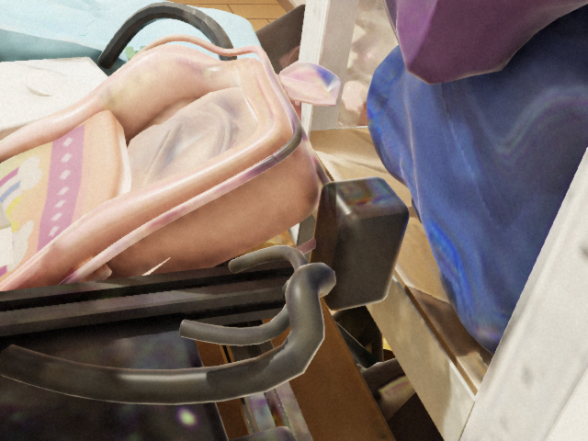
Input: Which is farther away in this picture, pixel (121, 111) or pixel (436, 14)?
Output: pixel (121, 111)
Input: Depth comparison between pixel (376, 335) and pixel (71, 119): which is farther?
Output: pixel (376, 335)
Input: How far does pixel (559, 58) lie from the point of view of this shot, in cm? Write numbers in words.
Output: twenty-two centimetres
